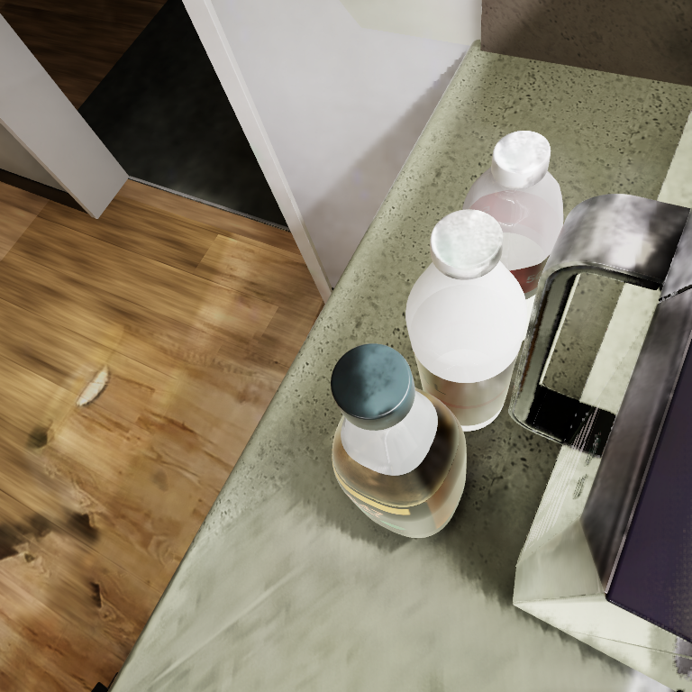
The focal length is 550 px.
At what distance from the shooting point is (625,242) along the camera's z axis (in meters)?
0.19

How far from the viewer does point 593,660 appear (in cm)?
34.9

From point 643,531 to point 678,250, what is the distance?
0.09 meters

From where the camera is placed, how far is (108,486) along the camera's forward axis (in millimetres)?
1409

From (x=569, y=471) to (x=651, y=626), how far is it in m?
0.12

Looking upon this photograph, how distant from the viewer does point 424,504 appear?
30.4 centimetres

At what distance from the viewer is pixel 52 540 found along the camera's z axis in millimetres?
1376

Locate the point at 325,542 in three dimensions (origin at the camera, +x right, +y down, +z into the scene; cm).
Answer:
(-1.5, 14.6, 41.0)

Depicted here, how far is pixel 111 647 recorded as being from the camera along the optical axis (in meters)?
1.24

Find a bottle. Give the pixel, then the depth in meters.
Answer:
[404, 496], 0.293 meters

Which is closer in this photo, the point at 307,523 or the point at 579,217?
the point at 579,217

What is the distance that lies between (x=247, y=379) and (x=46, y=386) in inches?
23.67

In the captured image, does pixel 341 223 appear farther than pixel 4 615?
No

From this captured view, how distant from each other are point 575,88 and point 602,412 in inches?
18.23

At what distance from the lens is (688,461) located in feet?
0.43

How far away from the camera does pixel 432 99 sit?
2.334 ft

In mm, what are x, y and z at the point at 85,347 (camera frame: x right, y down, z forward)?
(-757, 4, 1608)

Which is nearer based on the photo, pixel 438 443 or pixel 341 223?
pixel 438 443
